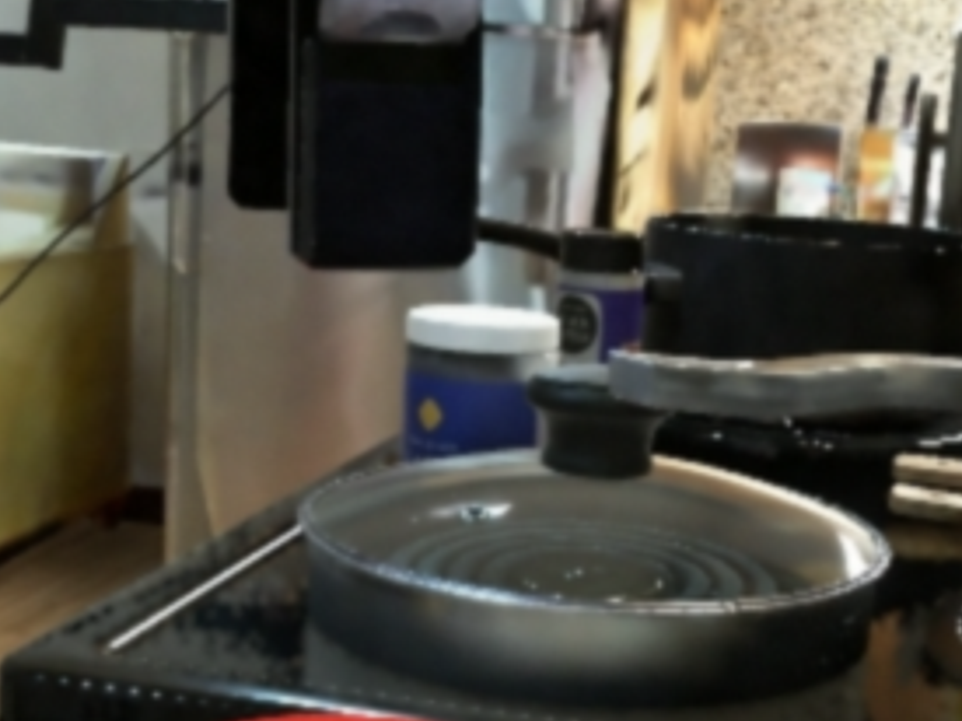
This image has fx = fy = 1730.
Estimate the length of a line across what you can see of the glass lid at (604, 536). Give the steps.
Real size ≈ 20.2 cm
Edges: (297, 516), (891, 556)
Size in pixels = √((891 − 297)² + (556 − 516)²) = 595 px
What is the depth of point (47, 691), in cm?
50.2
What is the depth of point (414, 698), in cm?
51.4
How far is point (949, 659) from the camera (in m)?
0.573
